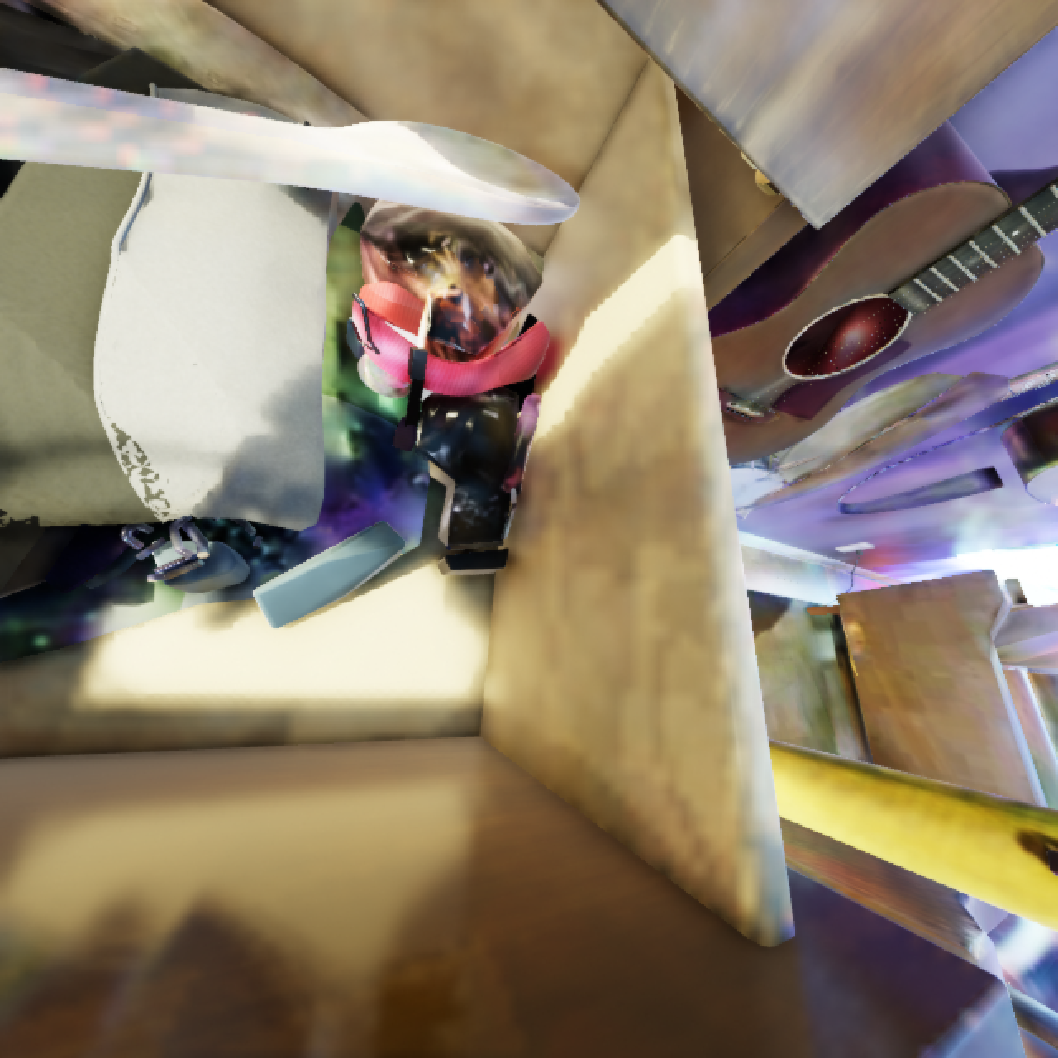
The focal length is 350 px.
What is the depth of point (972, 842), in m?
0.217
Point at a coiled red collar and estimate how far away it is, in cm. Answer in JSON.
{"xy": [379, 303], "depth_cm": 16.1}
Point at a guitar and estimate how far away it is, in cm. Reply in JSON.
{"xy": [1040, 475], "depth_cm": 65.5}
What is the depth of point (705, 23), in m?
0.083
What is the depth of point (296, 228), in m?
0.147
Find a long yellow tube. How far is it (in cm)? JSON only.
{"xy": [1000, 835], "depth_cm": 21.0}
